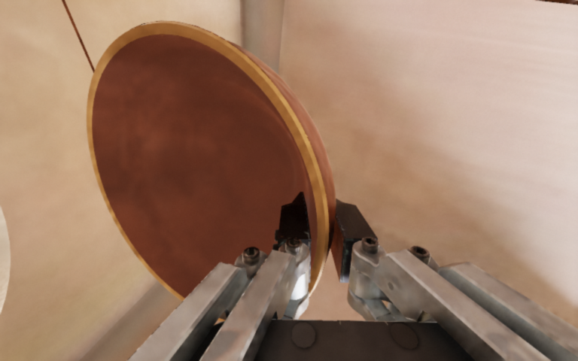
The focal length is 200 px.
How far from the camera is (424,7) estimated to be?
0.240 meters

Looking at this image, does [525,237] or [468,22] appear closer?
[468,22]

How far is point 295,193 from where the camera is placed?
5.82 inches

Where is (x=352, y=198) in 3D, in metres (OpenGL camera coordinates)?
(0.141, -0.041, -0.434)

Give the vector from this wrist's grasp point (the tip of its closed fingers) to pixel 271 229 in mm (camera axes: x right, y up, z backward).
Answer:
(-29, -30, -31)

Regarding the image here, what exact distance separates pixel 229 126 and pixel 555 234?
0.520 metres

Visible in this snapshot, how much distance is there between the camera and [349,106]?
1.095 feet

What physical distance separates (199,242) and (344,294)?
34.7cm

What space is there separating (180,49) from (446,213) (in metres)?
0.460

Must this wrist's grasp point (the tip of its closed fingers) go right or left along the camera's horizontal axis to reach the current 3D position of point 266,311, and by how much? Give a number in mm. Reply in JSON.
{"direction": "left", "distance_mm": 19}

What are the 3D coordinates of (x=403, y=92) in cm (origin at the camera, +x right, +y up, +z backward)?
(17.2, 13.2, -29.4)

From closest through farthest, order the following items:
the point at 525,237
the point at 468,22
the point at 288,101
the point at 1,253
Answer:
the point at 288,101 < the point at 1,253 < the point at 468,22 < the point at 525,237

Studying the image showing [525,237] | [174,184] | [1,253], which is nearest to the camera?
[1,253]

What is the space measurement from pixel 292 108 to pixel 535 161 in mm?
406

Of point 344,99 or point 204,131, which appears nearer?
point 204,131

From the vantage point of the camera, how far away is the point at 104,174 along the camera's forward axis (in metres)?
0.137

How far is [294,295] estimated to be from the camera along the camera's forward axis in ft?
0.207

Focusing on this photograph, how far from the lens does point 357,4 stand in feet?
0.858

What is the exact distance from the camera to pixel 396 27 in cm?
25.9

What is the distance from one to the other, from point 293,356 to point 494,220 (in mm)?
473

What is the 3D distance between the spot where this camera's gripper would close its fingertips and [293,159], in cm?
2.9

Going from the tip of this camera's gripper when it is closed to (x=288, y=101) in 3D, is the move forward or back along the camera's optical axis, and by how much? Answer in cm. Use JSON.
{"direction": "back", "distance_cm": 6.1}

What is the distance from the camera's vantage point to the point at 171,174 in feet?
0.540

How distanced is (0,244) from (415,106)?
42.2 centimetres

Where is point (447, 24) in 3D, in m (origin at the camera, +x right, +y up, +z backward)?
(0.194, 0.191, -0.240)

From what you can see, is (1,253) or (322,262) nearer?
(322,262)

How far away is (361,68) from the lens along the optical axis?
299 mm
